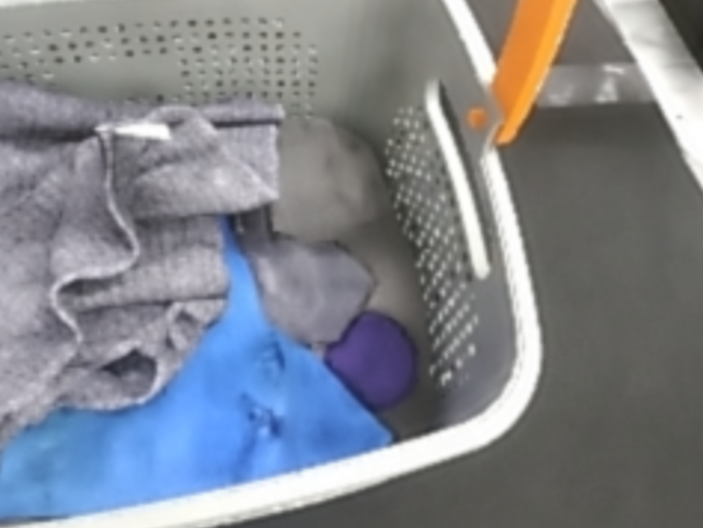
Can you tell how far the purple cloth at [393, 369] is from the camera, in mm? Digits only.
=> 334
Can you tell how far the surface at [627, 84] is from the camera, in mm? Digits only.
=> 515
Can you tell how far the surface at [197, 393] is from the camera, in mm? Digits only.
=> 285
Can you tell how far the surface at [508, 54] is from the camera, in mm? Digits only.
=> 217
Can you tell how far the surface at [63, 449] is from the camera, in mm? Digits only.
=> 257
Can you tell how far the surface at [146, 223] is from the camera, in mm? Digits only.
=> 304
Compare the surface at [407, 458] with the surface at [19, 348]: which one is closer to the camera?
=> surface at [407, 458]
